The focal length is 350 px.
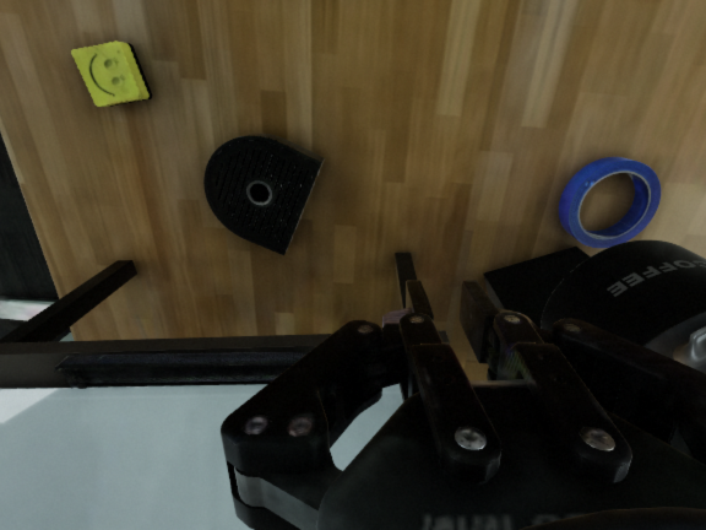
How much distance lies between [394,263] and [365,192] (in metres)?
0.101

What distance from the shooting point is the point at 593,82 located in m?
0.355

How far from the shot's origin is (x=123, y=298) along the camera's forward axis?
506 millimetres

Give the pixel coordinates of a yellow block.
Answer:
(104, 77)

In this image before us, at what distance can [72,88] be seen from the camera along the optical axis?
15.46 inches

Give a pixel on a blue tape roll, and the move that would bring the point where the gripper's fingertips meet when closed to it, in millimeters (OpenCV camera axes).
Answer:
(590, 172), offset (222, -120, 207)

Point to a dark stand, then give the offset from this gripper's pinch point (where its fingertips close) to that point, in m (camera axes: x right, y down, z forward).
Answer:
[21,351], offset (-0.301, 0.051, 0.129)

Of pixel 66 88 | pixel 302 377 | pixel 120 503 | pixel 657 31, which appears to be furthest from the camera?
pixel 66 88

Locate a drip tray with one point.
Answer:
(215, 171)

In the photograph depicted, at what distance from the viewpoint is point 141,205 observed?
0.445m

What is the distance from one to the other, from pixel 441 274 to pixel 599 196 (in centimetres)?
21.1

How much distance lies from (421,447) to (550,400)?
0.104ft

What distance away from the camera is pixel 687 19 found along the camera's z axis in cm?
32.6

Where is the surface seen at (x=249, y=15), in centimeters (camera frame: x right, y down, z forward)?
(-9.9, -24.2, 35.2)

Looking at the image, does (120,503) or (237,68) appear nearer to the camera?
(120,503)

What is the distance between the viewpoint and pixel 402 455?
7.4 cm

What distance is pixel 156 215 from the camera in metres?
0.450

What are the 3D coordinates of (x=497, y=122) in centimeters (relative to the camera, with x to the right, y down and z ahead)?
(15.9, -15.7, 37.8)

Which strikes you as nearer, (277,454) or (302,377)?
(277,454)

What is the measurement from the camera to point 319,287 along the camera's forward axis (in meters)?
0.482
